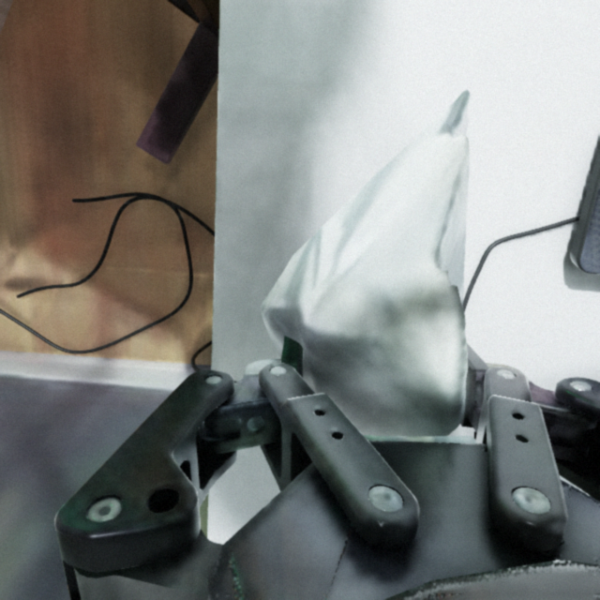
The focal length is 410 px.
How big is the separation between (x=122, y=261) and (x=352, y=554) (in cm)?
106.5

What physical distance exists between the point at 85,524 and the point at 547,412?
0.116m

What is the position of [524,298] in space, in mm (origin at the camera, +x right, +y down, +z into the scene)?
(163, -1, 299)

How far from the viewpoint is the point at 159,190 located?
3.183 feet

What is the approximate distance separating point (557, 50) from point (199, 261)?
34.33 inches

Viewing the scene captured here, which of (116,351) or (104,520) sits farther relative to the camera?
(116,351)

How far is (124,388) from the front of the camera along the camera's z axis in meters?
0.985

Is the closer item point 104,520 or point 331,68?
point 104,520

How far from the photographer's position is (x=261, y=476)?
348 millimetres

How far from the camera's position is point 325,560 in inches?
2.61

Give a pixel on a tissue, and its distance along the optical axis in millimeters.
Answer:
(380,373), 111 millimeters

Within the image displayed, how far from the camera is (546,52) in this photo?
252 mm

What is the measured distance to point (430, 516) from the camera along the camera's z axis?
0.075 meters

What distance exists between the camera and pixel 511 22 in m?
0.247

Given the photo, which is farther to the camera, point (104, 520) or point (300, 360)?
point (300, 360)

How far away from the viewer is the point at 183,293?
1.046 metres

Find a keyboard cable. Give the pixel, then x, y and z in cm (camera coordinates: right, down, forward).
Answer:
(574,218), at (18.6, -5.5, 27.9)

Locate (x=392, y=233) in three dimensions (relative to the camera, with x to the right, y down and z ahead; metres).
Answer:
(0.024, -0.017, 0.108)

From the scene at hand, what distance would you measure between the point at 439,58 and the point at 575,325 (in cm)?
21.2
